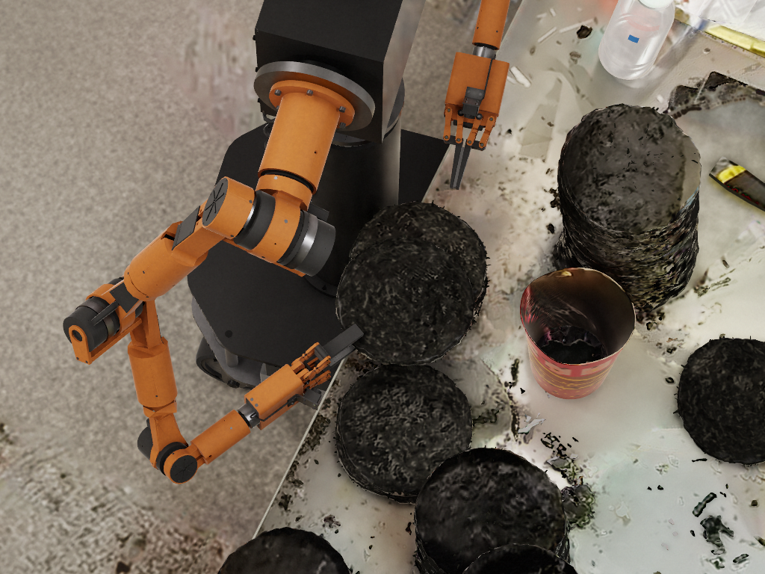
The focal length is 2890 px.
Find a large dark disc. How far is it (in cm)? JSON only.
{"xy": [429, 300], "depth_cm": 438.3}
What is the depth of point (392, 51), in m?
3.893
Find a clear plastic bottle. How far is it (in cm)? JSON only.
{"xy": [624, 54], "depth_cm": 458.6}
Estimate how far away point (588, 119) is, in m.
4.278
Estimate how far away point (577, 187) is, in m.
4.235
